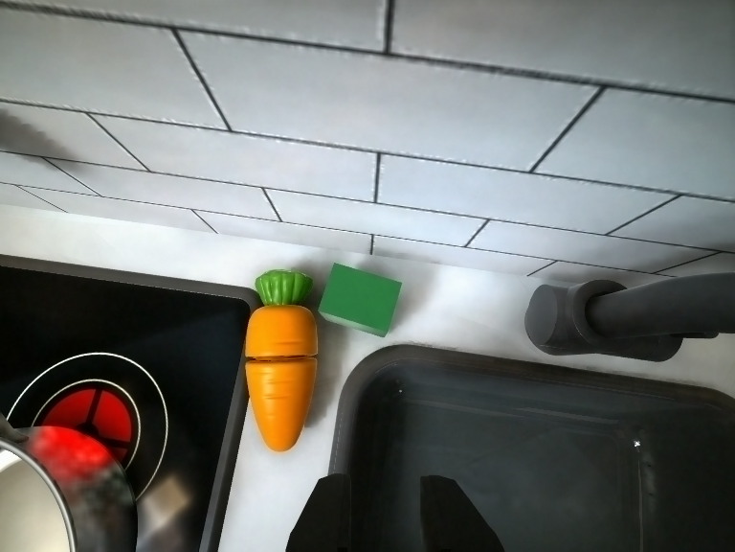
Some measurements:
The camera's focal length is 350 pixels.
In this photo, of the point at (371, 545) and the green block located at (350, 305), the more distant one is the point at (371, 545).
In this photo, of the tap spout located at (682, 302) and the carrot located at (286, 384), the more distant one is the carrot.
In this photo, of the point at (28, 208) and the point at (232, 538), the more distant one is the point at (28, 208).
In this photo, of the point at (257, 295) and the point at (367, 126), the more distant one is the point at (257, 295).
